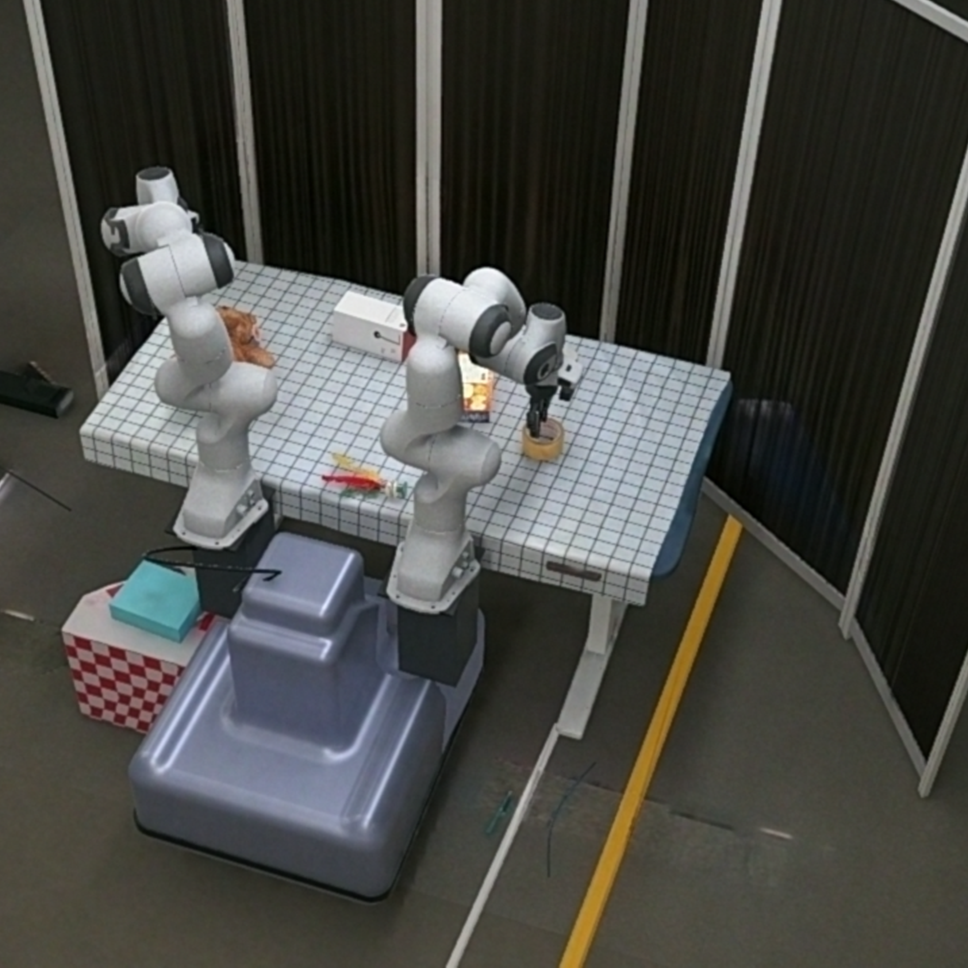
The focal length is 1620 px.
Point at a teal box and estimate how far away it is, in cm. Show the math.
Pixel: (158, 588)
Endpoints: (121, 587), (200, 616)
Apparent span = sqrt((200 - 121)**2 + (616 - 587)**2) = 84 px
Real span ~ 19.8 cm
Depth = focal length * real span / apparent span = 1620 * 19.8 / 84 = 381.9 cm
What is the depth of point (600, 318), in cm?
490.1
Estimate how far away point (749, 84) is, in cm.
379.4
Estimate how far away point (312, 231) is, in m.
4.53
